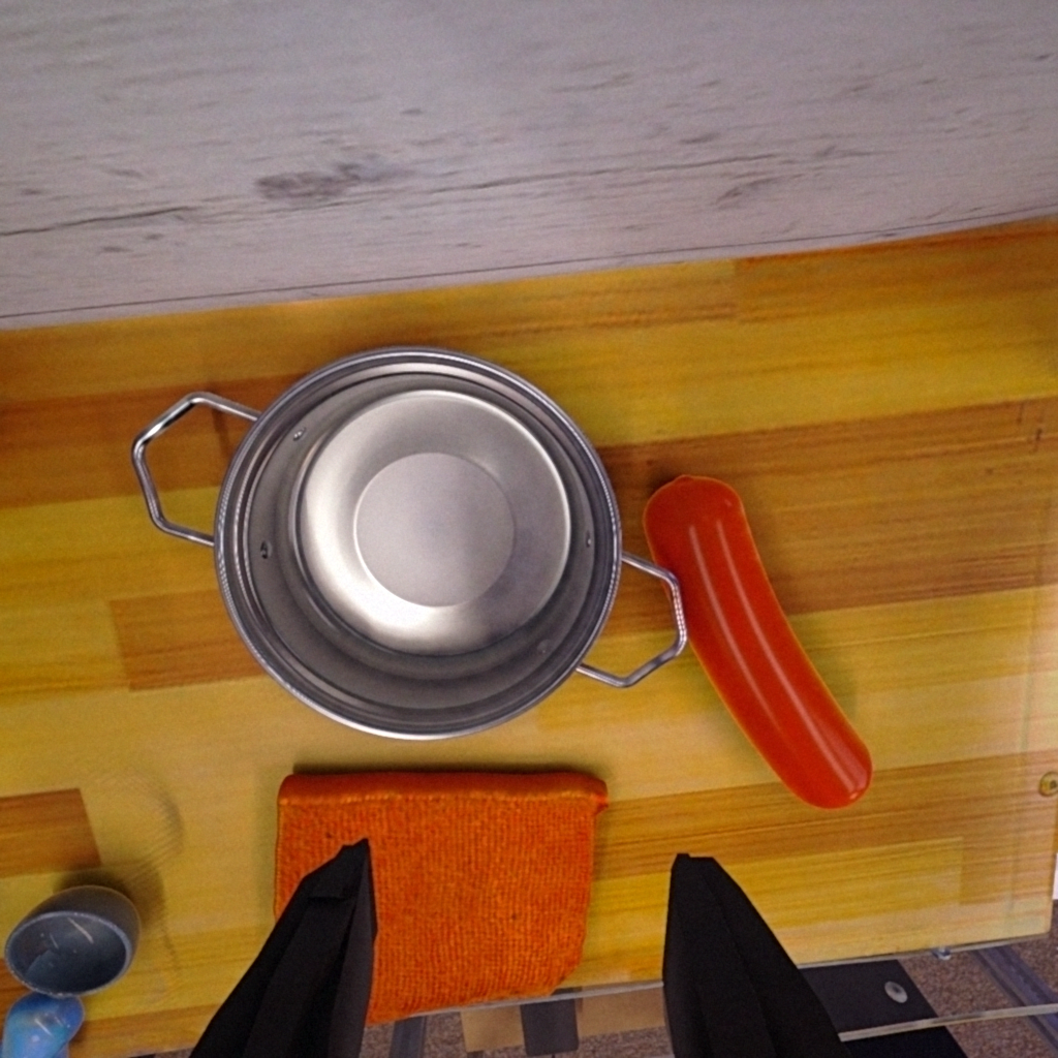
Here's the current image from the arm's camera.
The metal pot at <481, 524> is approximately 10 centimeters in width.
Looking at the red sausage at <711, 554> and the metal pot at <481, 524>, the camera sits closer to the red sausage.
